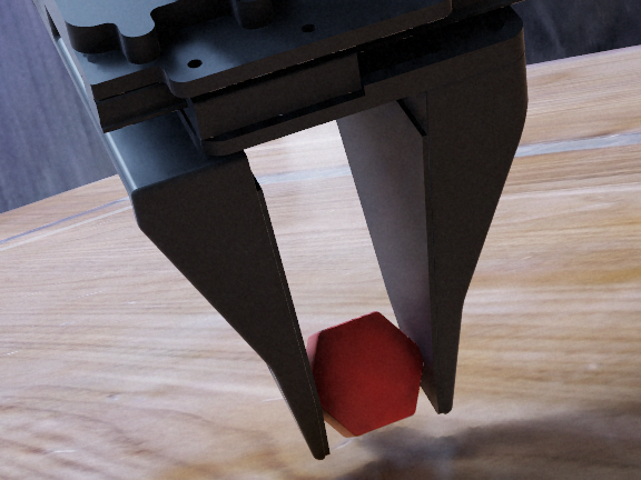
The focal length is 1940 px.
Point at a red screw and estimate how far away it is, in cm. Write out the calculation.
Pixel: (381, 363)
Endpoints: (348, 320), (386, 425)
Apparent span = sqrt((386 - 348)^2 + (425 - 320)^2) = 112 px
Physical span ≈ 2.2 cm
Depth = focal length * physical span / apparent span = 1940 * 2.2 / 112 = 38.1 cm
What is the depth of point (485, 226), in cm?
36.0
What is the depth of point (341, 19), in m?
0.325
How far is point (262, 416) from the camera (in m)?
0.459
